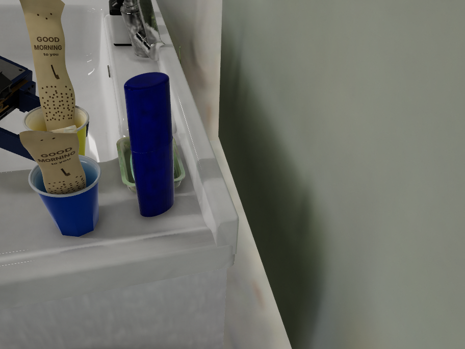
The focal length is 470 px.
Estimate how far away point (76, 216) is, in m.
0.54
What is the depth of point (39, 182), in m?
0.54
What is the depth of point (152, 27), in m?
0.80
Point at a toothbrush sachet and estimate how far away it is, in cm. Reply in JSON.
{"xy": [63, 152], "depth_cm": 44.7}
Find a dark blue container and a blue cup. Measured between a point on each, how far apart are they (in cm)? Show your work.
Dark blue container: at (148, 105), depth ≈ 49.7 cm
Blue cup: at (77, 216), depth ≈ 53.7 cm
Offset in the image plane ≈ 15.1 cm
Depth offset = 53.7 − 49.7 = 4.0 cm
Distance = √(offset in the image plane² + depth offset²) = √(15.1² + 4.0²) = 15.6 cm
